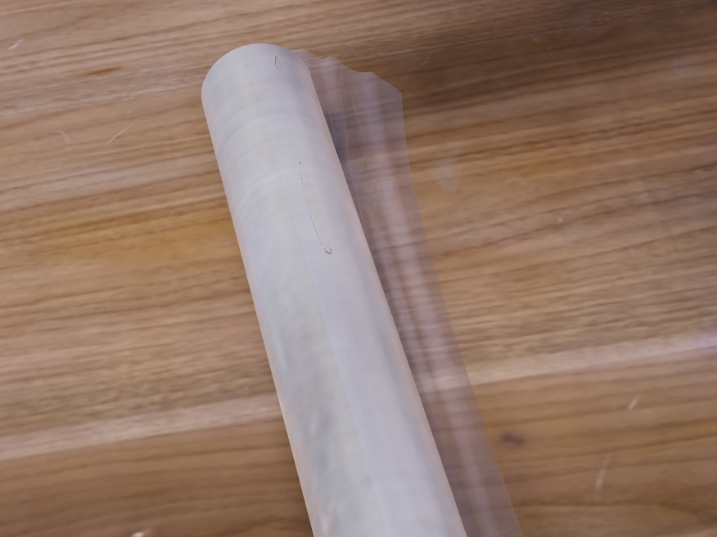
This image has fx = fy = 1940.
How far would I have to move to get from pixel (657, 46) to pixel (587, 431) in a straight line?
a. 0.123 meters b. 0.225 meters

b

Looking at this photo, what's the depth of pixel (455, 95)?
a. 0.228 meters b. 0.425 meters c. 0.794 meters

c

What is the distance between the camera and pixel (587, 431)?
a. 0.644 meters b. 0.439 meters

a

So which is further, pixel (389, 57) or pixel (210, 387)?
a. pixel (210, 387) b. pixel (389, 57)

b

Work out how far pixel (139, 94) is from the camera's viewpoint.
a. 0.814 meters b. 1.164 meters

a

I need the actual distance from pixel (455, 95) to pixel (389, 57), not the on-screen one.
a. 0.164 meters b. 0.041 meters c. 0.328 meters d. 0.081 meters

b

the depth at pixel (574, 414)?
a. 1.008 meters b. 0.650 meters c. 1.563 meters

b

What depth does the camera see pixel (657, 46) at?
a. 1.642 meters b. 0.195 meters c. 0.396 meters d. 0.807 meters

d

